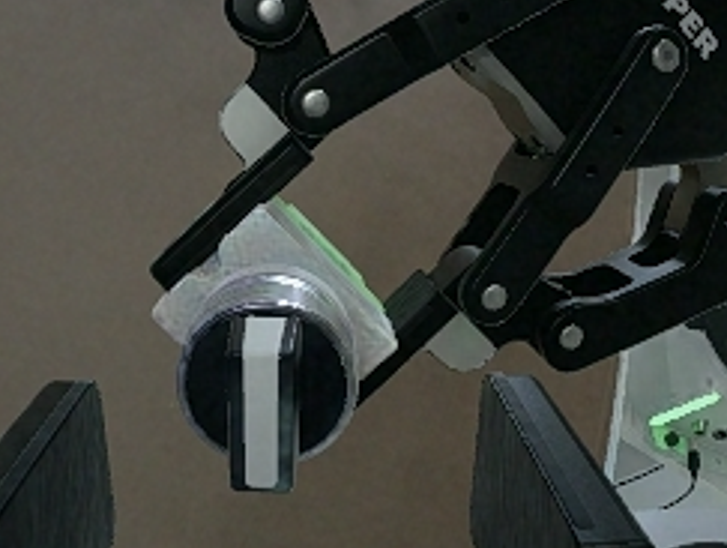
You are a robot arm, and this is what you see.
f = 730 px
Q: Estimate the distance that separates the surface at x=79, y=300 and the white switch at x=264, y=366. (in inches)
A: That's roughly 12.2 inches.
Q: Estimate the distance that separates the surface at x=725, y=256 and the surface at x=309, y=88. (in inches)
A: That's roughly 3.6 inches.
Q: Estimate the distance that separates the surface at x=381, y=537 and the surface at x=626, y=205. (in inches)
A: That's roughly 16.7 inches.
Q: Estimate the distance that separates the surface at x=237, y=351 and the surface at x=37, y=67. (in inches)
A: That's roughly 16.3 inches.
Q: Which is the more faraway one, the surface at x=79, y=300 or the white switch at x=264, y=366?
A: That would be the surface at x=79, y=300.
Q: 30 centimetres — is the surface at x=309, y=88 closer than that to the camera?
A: yes
